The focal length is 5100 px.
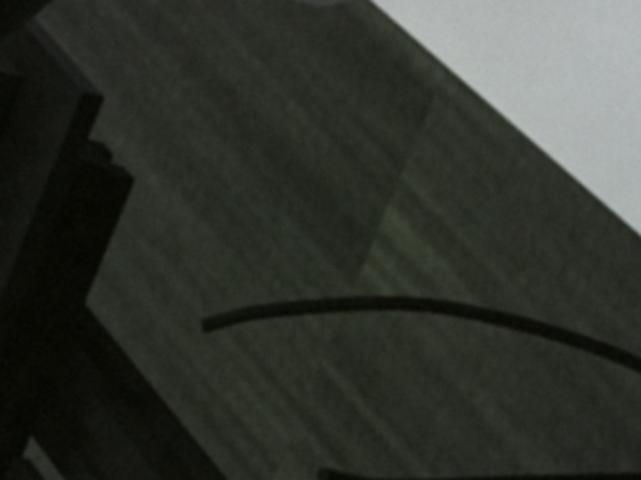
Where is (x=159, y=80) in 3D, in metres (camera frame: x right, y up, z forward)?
(-0.102, 0.101, 3.227)

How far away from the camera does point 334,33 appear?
3.048 metres

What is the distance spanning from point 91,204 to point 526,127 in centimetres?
25.6

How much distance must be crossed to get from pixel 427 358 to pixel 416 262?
0.206 feet

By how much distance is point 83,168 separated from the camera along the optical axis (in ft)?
5.372

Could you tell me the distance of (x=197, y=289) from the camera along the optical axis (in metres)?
3.129

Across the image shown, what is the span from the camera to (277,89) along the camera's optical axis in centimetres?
309.4

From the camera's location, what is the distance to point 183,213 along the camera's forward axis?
316.4 cm

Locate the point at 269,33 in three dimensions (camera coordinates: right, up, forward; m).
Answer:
(-0.031, 0.126, 3.116)

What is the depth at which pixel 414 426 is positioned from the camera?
2879 mm

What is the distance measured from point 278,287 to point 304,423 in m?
0.099

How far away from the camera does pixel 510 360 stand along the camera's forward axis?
2807 mm

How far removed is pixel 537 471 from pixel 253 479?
306 mm

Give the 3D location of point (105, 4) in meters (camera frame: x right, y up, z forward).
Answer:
(-0.139, 0.153, 3.312)

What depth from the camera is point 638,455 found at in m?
2.681

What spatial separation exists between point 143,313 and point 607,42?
1.800 m

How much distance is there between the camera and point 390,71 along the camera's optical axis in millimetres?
2982
